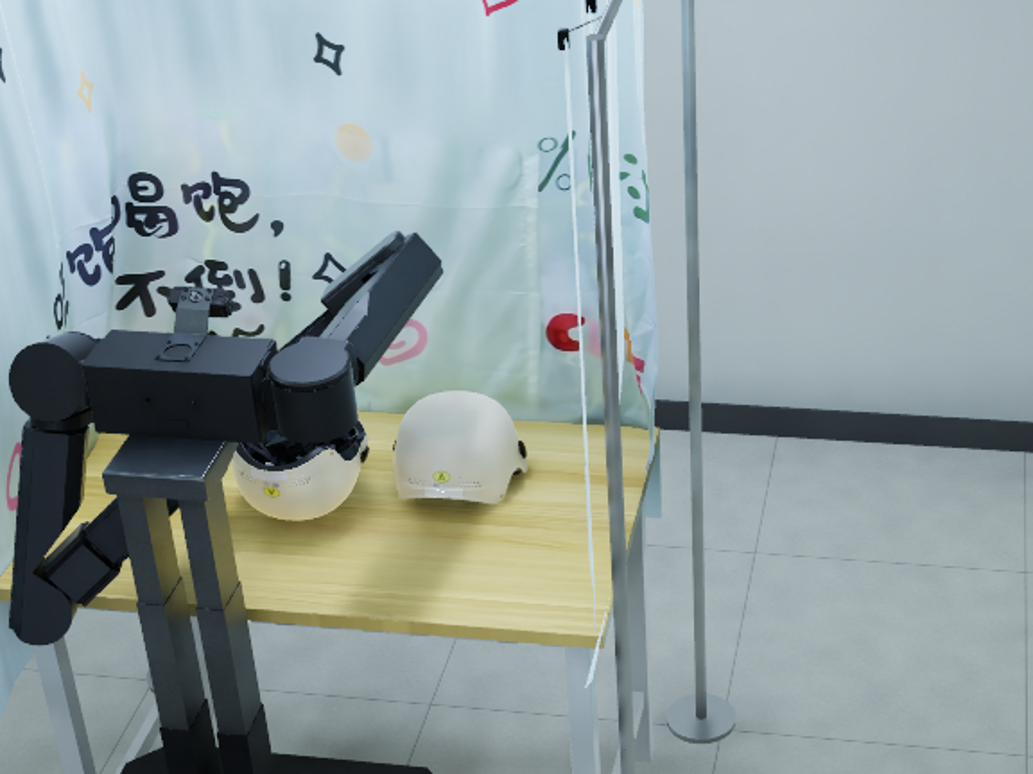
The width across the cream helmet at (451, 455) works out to 0.7 ft.
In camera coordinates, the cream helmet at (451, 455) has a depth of 10.8 ft.
